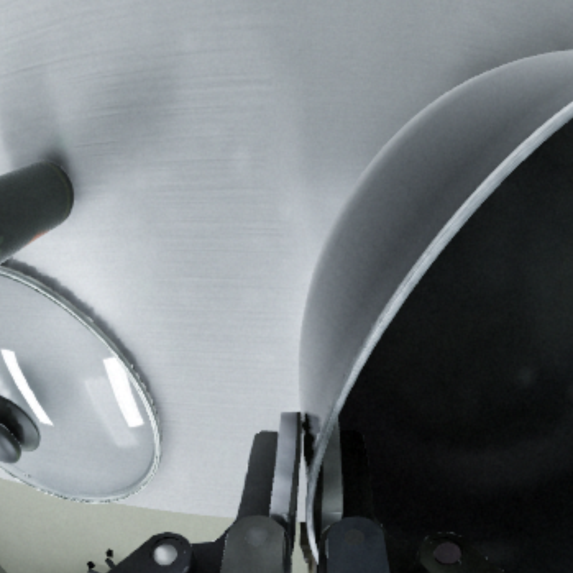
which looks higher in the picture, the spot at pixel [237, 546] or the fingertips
The fingertips.

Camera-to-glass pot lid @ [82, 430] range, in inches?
10.4

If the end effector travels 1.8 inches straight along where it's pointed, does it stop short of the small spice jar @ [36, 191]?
Yes.

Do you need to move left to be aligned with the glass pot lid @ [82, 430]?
Yes.

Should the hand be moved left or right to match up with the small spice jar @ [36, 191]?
left

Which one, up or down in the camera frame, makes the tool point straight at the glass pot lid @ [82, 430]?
down

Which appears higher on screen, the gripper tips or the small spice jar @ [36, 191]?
The small spice jar @ [36, 191].

